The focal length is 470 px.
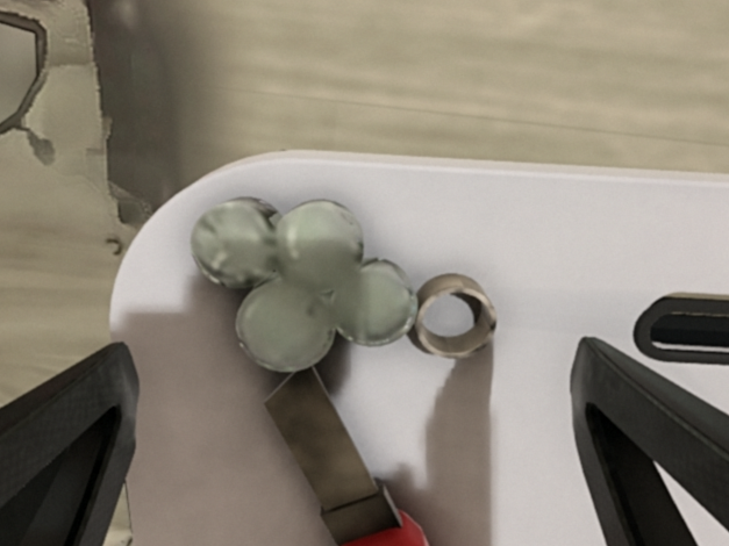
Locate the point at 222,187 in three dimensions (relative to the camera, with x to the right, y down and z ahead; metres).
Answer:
(-0.039, -0.024, 0.126)

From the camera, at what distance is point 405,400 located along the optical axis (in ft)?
0.505

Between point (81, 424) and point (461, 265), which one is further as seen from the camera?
point (461, 265)

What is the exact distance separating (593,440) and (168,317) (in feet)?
0.368

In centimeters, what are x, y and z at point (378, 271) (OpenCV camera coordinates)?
(0.3, -0.1, 12.4)

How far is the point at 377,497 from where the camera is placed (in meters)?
0.155

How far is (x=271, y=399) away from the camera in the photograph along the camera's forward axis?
0.465ft

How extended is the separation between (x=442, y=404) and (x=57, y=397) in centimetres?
10.8

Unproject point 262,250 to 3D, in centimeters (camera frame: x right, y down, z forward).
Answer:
(-2.7, -0.7, 11.9)

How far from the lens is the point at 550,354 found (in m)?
0.149

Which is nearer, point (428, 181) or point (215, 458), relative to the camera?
point (428, 181)

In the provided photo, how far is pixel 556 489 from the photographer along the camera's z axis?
16.9 centimetres

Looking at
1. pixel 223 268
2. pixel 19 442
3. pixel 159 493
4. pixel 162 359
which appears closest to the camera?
pixel 19 442

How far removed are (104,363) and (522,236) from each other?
106 mm

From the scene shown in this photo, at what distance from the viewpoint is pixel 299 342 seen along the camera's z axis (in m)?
0.130

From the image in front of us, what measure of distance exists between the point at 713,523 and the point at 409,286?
13.8 centimetres

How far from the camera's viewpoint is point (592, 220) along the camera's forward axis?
5.19 inches

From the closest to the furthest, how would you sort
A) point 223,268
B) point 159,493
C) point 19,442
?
1. point 19,442
2. point 223,268
3. point 159,493

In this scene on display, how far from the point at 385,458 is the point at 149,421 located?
0.076 metres

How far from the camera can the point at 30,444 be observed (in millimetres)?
71

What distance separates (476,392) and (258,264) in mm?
79

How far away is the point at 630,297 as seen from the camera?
0.142 m
